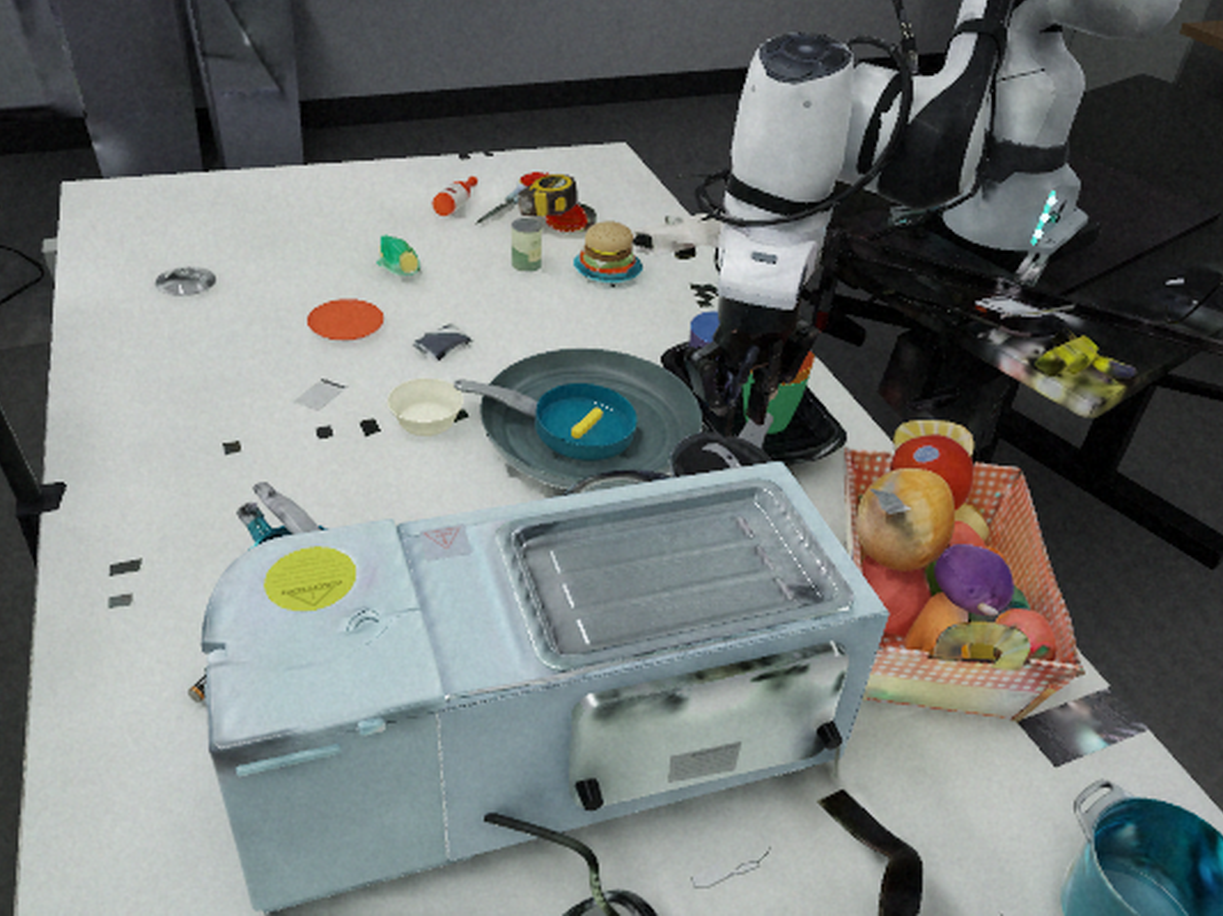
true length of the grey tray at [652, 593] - 22.8 centimetres
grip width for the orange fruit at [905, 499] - 8.4 centimetres
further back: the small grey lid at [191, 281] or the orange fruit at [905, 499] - the small grey lid
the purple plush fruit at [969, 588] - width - 7.0 centimetres
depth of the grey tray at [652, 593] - 73.8 centimetres
